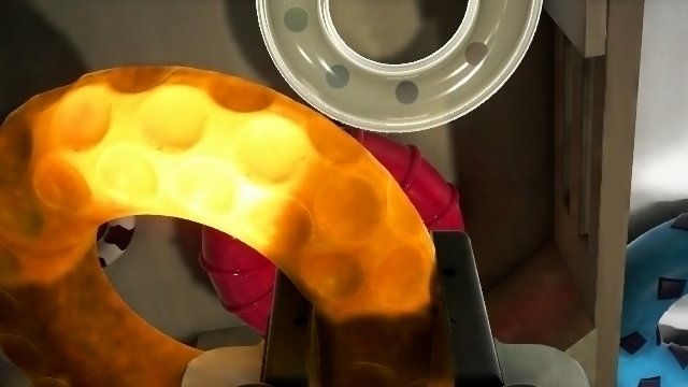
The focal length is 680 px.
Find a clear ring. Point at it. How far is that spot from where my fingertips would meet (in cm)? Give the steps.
Where the fingertips would meet: at (374, 271), depth ≈ 13.1 cm
Clear ring: at (363, 94), depth ≈ 20.6 cm
Forward = object depth - fingertip depth = 20.6 - 13.1 = 7.5 cm
Right of the fingertips ≈ 0.0 cm
Down from the fingertips ≈ -4.5 cm
Distance = √(forward² + right² + down²) = √(7.5² + 0.0² + (-4.5)²) = 8.7 cm
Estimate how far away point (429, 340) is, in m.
0.114
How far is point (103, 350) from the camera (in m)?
0.130
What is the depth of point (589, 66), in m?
0.192
